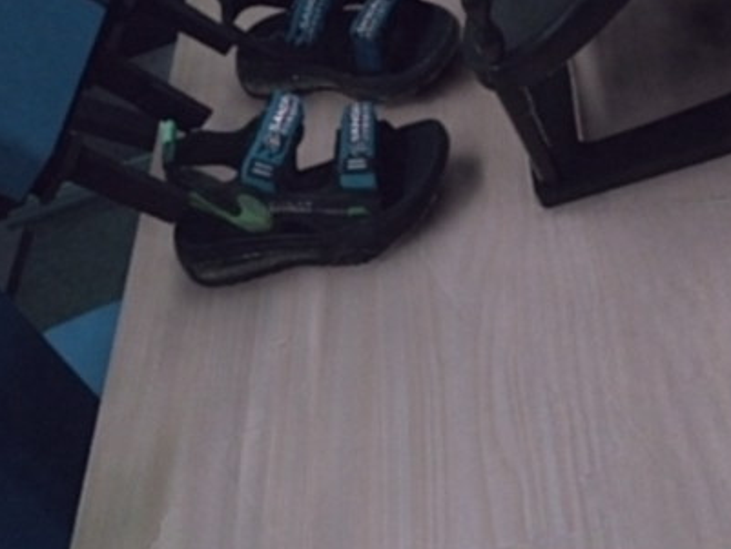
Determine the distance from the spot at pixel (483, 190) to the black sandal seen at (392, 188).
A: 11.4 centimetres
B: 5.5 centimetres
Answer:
B: 5.5 centimetres
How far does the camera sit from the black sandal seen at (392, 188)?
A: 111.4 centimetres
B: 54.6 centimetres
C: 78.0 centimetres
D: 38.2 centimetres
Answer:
C: 78.0 centimetres
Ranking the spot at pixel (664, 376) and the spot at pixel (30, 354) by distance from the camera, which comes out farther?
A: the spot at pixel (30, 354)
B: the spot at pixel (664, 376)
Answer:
A: the spot at pixel (30, 354)
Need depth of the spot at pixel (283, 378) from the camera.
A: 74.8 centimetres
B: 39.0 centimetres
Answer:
A: 74.8 centimetres
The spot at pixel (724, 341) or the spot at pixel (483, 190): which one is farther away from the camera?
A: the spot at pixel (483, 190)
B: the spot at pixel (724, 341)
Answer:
A: the spot at pixel (483, 190)
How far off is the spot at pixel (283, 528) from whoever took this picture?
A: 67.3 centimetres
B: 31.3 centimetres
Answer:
A: 67.3 centimetres
